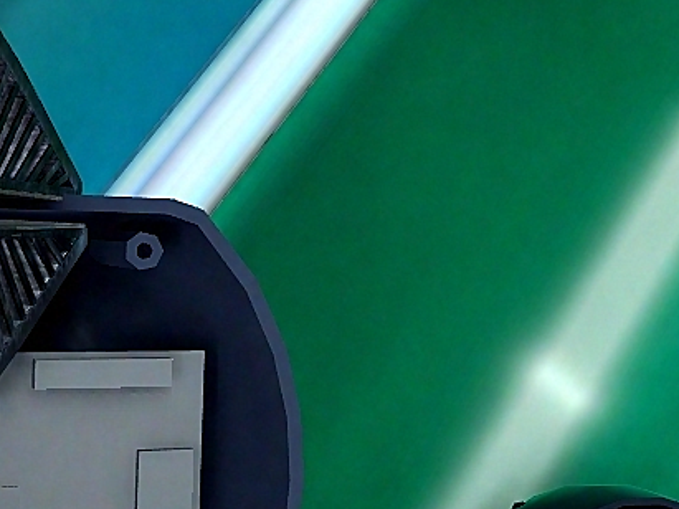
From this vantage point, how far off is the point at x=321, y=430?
I'd say 40.5 cm.
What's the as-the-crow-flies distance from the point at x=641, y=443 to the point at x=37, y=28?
~25.1 cm
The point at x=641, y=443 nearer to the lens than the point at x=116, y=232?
no
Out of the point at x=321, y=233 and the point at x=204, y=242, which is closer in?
It's the point at x=204, y=242.
